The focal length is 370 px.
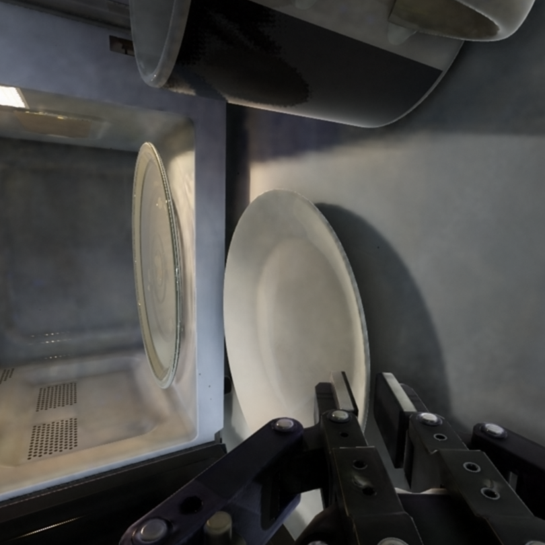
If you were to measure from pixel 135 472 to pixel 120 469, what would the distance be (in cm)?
1.9

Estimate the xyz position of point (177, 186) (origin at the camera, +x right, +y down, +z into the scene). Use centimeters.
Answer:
(-8.9, -8.2, 36.0)

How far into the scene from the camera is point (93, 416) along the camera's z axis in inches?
15.86

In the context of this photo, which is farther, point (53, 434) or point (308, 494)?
point (53, 434)

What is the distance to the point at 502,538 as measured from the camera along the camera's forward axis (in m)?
0.060

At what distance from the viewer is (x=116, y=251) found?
0.543 metres

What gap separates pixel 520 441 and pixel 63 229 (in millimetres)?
549

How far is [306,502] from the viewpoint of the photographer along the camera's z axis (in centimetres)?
25.1

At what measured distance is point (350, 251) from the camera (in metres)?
0.197

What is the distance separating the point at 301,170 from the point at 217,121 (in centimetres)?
10.8

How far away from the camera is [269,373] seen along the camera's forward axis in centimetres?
28.7

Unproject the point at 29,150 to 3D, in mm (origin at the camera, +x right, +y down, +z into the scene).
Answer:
(-293, -147, 472)

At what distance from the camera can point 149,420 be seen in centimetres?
39.0

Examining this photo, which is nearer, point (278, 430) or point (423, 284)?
point (278, 430)

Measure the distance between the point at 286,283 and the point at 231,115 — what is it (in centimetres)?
17.8

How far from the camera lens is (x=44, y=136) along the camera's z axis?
0.434 metres

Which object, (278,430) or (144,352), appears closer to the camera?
(278,430)
